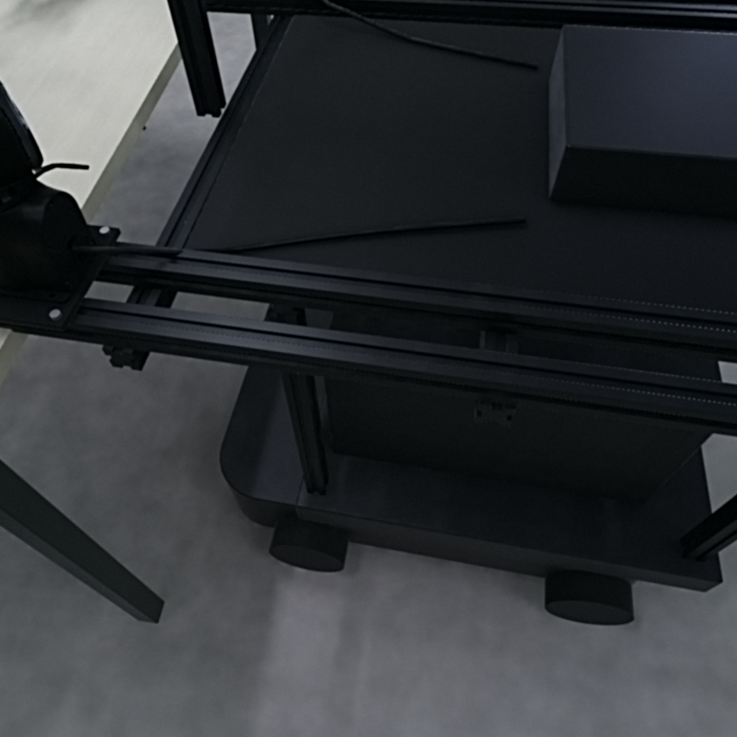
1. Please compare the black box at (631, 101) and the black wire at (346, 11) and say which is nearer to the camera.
The black box
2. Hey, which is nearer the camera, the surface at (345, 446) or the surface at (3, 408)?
The surface at (345, 446)
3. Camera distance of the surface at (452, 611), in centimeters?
~113.3 centimeters
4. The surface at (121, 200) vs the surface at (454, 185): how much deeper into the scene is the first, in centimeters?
~109.8 centimeters
